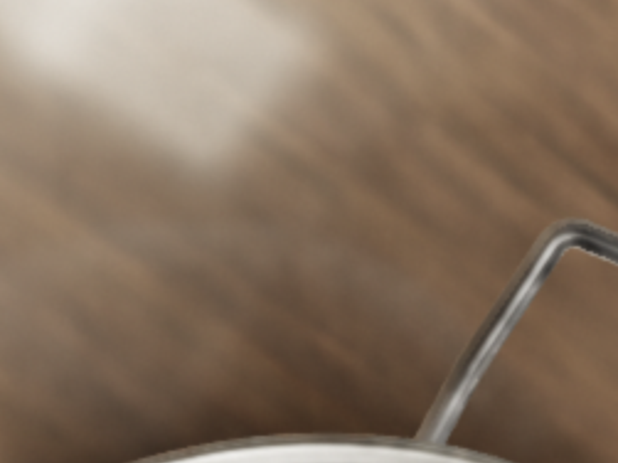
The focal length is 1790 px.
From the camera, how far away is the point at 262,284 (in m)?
0.176

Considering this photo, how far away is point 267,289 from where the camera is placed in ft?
0.577

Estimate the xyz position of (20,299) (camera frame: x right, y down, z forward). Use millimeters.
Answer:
(-28, 6, 171)

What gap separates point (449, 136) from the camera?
0.176 m

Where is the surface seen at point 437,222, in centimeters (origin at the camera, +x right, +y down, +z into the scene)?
(1.3, -0.1, 17.8)

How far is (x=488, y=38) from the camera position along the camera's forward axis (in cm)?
17.4

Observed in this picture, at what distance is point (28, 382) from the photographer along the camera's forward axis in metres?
0.173

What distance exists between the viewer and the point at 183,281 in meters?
0.174

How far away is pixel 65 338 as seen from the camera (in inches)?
6.81

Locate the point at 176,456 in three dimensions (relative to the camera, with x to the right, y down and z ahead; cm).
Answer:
(-1.0, 1.7, 13.9)

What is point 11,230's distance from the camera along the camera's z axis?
0.556 ft

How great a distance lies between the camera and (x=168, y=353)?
6.91 inches
